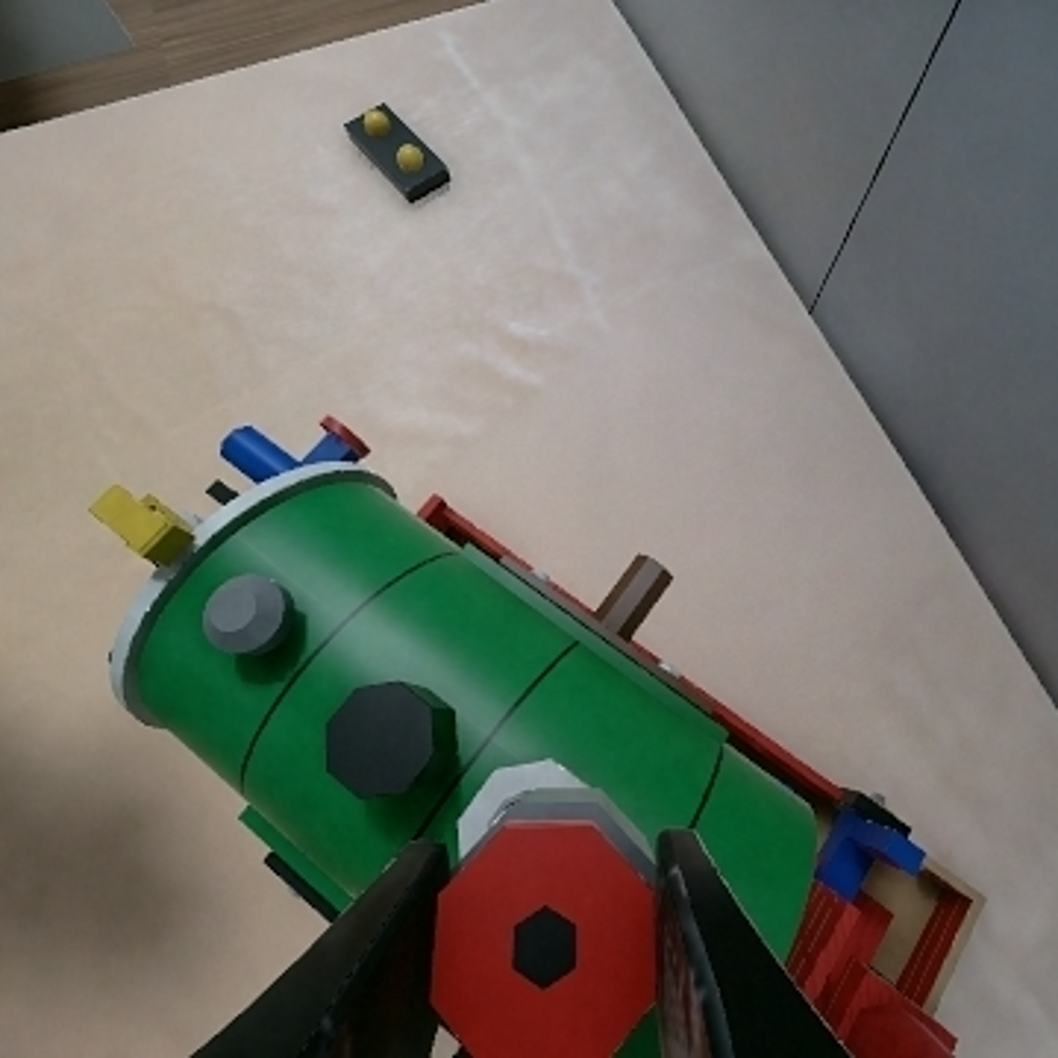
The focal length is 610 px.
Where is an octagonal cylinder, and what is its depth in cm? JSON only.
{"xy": [518, 927], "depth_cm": 7.8}
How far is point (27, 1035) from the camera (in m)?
0.29
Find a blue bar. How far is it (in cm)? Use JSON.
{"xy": [850, 856], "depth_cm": 26.7}
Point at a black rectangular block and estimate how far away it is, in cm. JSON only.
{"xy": [427, 177], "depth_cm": 44.0}
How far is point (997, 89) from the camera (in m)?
0.25
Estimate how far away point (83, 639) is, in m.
0.35
